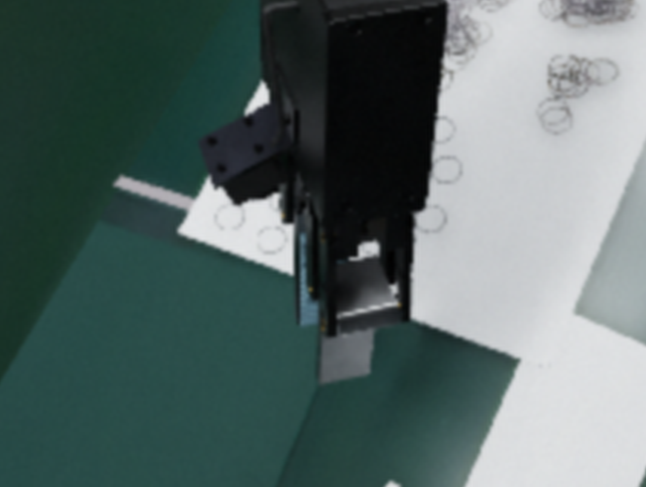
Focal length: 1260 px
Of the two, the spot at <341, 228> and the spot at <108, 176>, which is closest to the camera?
spot at <341, 228>
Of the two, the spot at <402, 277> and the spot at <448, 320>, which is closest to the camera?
spot at <402, 277>
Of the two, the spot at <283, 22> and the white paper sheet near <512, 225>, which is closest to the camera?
spot at <283, 22>
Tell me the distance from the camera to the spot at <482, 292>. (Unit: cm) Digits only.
68.5
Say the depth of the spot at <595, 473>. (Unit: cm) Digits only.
63.5
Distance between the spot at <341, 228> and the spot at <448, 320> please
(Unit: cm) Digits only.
23.3
